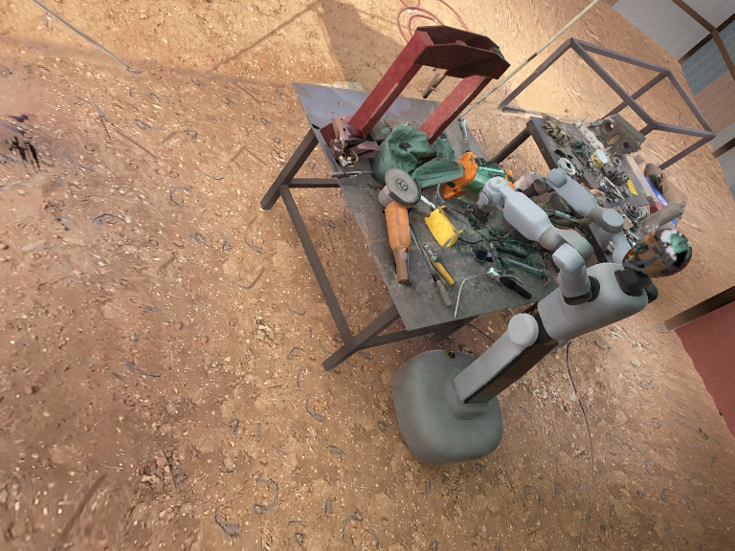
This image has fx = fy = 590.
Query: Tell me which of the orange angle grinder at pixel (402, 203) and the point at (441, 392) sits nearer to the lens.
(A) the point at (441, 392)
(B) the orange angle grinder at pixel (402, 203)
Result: B
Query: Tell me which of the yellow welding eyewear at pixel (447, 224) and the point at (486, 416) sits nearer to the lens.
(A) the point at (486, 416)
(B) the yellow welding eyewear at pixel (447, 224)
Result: B
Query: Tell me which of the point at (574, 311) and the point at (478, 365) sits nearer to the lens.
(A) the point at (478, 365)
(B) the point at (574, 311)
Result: B
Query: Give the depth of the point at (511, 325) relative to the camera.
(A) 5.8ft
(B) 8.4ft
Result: B
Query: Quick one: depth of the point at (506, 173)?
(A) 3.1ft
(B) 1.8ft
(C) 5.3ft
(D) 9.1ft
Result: D
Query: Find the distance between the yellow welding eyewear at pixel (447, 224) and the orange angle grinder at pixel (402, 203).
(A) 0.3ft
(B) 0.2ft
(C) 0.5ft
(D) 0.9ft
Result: D
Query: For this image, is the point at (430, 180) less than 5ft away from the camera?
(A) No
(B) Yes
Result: A
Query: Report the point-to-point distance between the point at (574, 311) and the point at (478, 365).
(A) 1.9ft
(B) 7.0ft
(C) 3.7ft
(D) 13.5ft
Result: A
